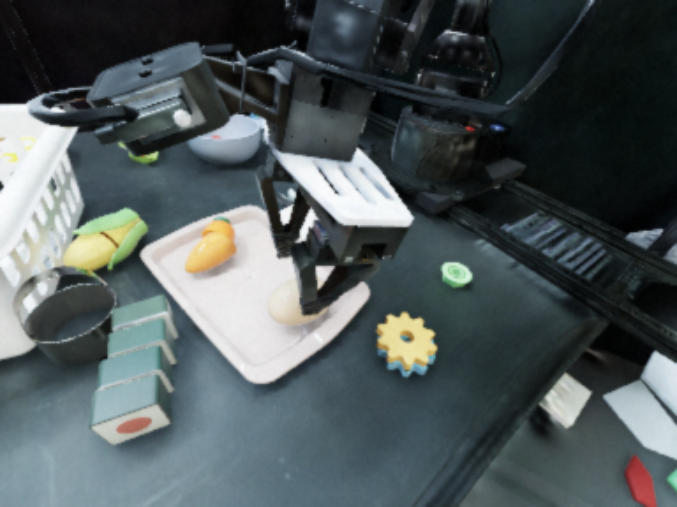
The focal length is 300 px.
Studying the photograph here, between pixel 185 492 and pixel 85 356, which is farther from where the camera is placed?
pixel 85 356

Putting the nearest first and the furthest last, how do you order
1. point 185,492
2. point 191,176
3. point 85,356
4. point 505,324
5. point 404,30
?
1. point 404,30
2. point 185,492
3. point 85,356
4. point 505,324
5. point 191,176

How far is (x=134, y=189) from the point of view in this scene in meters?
0.44

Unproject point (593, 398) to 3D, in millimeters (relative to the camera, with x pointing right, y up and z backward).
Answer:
(371, -211, -430)

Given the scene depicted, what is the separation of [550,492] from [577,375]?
0.596 feet

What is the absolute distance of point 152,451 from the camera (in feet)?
0.68

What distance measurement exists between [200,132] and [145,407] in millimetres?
171

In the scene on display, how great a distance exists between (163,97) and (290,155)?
0.208 feet

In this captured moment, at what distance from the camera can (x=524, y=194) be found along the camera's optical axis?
0.52m

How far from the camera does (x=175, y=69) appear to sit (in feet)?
0.40

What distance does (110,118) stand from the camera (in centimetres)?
10.6

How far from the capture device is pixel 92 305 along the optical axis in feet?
0.91

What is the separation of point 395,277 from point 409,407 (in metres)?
0.15

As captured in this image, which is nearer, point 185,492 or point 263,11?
point 185,492

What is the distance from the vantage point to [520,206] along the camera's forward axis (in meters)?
0.51

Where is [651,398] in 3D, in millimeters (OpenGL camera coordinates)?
(464, -215, -435)

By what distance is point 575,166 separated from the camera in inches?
19.72
